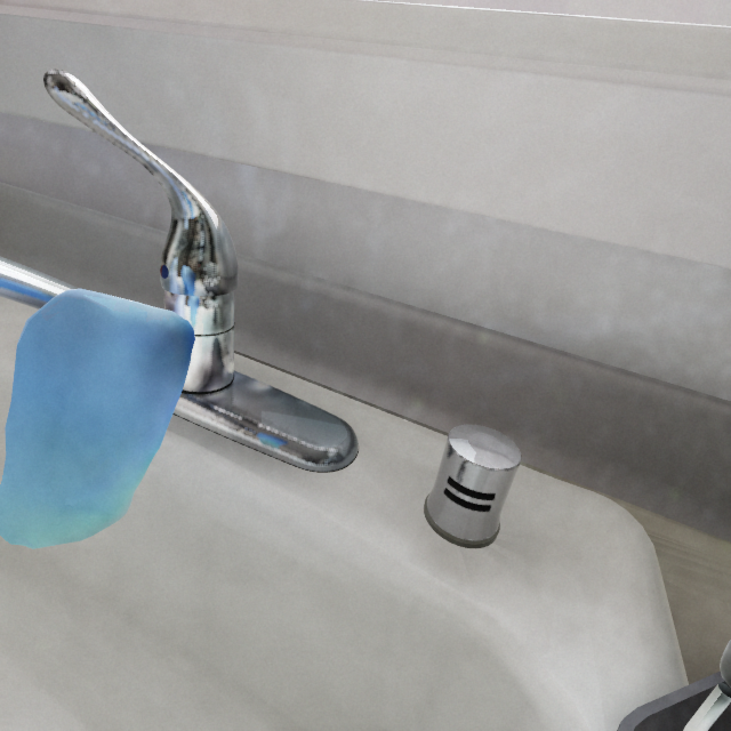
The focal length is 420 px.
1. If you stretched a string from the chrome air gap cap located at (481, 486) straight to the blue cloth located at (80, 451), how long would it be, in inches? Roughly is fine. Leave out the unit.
7
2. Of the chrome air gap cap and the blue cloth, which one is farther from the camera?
chrome air gap cap
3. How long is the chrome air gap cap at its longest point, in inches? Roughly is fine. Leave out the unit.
3
